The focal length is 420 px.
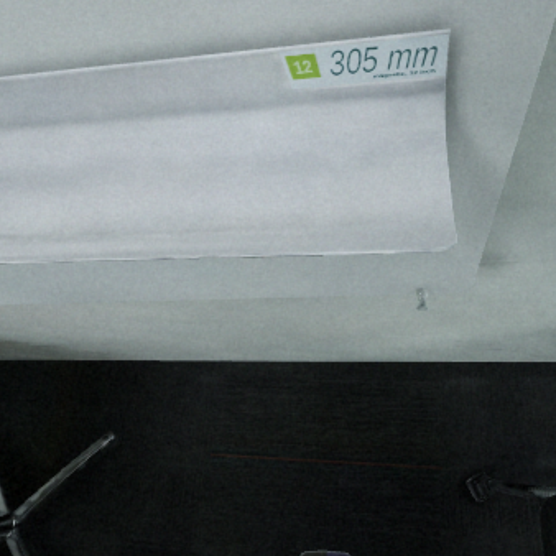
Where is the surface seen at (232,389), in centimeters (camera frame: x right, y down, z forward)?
(-11.1, 29.5, 126.6)

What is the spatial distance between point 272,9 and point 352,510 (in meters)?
1.16

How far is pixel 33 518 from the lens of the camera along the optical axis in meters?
1.35

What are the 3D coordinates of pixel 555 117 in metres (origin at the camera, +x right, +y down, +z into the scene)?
(0.133, -0.078, 0.177)

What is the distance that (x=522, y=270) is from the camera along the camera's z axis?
379mm

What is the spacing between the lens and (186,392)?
4.294 ft

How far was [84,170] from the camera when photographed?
17.3 centimetres

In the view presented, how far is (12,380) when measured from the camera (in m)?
1.52

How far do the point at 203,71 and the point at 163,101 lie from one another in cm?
2.3

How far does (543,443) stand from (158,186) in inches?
44.55

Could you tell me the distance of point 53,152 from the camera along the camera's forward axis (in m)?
0.18

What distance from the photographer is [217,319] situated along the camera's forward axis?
0.67 metres

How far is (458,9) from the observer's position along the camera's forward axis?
0.10 m

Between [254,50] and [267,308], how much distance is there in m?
0.47

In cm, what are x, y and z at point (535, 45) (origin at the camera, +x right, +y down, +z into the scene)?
(7.6, -6.9, 10.8)

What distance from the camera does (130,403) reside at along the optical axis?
4.450 feet

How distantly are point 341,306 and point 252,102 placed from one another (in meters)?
0.43
